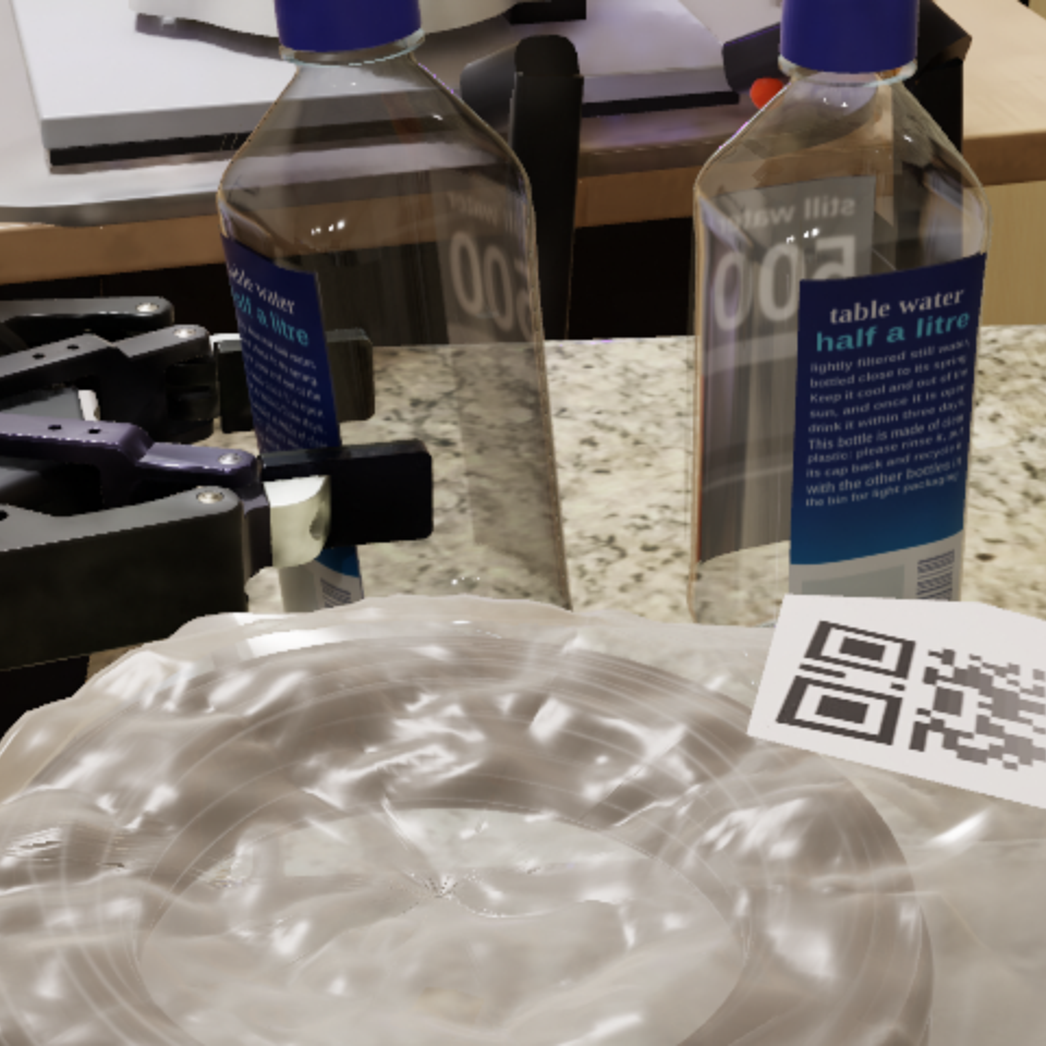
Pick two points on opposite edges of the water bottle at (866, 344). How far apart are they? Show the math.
Physical size ≈ 7.2 cm
Opposite edges: (686, 337), (980, 349)
Size in pixels = √((980 - 686)² + (349 - 337)²) = 294 px
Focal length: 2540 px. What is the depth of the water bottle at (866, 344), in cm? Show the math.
Distance from the camera = focal length × physical size / size in pixels = 2540 × 7.2 / 294 = 62.2 cm
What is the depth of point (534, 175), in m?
0.95
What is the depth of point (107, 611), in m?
0.52
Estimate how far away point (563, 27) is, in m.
1.06
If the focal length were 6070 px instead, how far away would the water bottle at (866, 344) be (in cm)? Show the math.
Distance from the camera = focal length × physical size / size in pixels = 6070 × 7.2 / 294 = 148.7 cm
